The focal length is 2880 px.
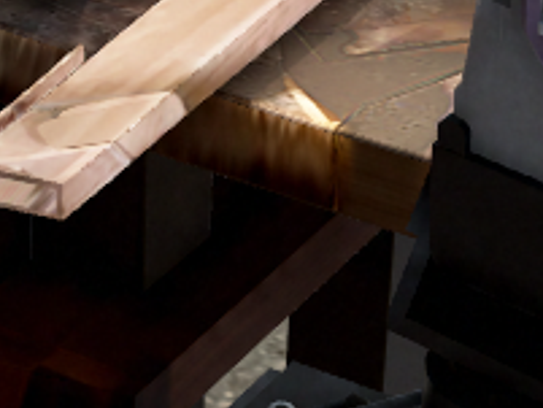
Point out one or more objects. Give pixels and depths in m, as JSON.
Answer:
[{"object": "reddish wooden plank", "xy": [147, 74], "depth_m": 1.246}]

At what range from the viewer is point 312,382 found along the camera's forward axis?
104.2 centimetres

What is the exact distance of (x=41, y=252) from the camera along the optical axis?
1.50 m

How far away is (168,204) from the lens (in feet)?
4.83

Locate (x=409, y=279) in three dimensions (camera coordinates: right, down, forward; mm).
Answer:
(45, 25, 953)

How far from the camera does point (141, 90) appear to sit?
1234mm

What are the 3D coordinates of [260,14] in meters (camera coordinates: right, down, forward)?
(-0.005, -0.085, 1.294)

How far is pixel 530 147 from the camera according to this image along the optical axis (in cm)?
89.9

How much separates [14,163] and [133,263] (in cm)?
29.6

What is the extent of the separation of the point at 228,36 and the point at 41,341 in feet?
0.77

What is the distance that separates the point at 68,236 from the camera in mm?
1485

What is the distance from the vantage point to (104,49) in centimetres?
126.3

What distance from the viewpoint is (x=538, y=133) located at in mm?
895
